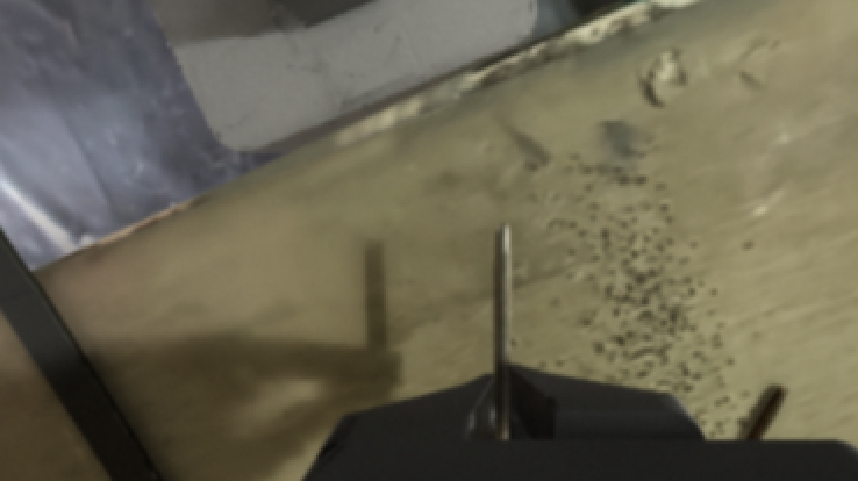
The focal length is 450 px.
> Compute the distance from the fingertips to the black strip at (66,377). Use inches. Digits only.
6.6
